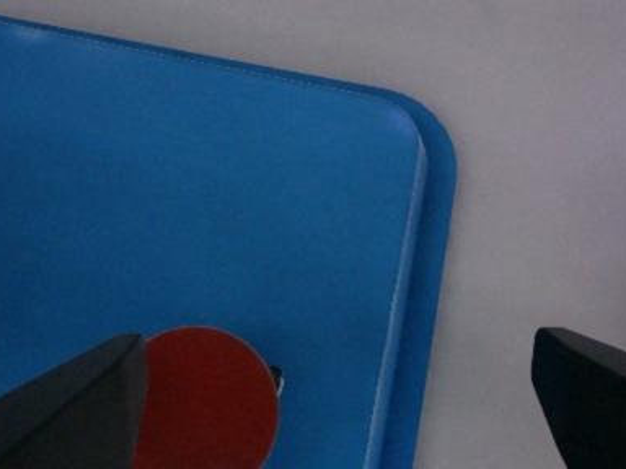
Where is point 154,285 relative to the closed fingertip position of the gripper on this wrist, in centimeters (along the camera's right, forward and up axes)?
(-6.2, 11.5, 0.3)

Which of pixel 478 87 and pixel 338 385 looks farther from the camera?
pixel 478 87

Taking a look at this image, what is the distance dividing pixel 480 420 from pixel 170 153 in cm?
15.9

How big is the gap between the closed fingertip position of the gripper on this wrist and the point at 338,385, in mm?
112

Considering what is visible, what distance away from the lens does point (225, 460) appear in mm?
136

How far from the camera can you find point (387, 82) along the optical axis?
29.3cm

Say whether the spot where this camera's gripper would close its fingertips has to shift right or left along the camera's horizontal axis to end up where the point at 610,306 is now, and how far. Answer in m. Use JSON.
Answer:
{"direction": "right", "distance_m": 0.118}

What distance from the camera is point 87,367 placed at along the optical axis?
8.9cm

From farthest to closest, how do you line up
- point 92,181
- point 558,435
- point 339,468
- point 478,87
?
1. point 478,87
2. point 92,181
3. point 339,468
4. point 558,435

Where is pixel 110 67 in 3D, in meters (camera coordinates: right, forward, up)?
(-0.081, 0.252, 0.067)

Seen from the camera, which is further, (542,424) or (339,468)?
(542,424)

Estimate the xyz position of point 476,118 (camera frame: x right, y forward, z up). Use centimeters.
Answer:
(7.4, 28.9, 5.2)

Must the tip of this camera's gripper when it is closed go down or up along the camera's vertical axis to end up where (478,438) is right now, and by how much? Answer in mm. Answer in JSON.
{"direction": "down", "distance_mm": 58}

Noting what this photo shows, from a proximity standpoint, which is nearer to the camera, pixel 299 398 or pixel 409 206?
pixel 299 398

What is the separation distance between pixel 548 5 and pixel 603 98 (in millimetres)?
53

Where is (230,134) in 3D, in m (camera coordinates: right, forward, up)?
(-0.032, 0.245, 0.039)

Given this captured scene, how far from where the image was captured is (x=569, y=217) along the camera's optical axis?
277mm

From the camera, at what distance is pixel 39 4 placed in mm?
299

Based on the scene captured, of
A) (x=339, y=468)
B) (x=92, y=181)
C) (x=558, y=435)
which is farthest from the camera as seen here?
(x=92, y=181)

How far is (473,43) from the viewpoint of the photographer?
30.0cm

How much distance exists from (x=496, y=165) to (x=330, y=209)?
8.9 centimetres

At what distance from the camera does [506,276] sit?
269 mm

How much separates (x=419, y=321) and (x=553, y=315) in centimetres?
5.6

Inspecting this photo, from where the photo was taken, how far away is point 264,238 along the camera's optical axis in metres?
0.23

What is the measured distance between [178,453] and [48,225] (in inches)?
5.04

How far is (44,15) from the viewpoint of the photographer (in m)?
0.30

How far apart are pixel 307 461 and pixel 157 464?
87mm
